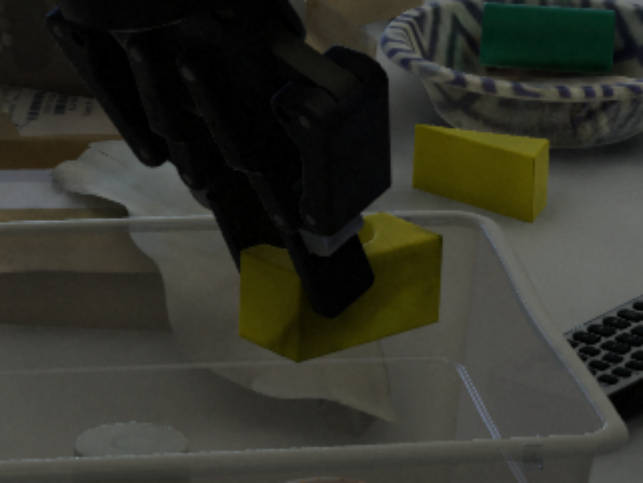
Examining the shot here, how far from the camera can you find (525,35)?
5.916ft

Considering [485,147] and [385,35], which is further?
[385,35]

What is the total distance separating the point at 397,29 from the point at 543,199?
0.490 feet

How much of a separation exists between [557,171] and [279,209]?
550mm

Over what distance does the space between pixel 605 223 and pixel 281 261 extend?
1.507 feet

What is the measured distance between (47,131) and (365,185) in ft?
1.465

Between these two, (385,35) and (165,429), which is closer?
(165,429)

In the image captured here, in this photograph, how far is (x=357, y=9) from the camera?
191.0 centimetres

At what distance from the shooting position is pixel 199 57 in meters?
1.165

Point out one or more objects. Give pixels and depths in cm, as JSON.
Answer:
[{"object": "green block", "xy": [547, 29], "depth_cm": 180.3}]

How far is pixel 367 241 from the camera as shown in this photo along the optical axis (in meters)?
1.266

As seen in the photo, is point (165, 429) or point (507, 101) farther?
point (507, 101)

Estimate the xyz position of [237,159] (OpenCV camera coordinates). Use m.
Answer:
(-0.025, -0.025, 1.180)

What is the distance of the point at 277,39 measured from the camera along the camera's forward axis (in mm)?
1152

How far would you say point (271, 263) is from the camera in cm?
122.7

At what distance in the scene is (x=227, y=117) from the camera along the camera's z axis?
117.1cm

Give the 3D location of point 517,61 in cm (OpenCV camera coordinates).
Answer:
(9.0, -8.3, 180.9)

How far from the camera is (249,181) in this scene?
1.233m
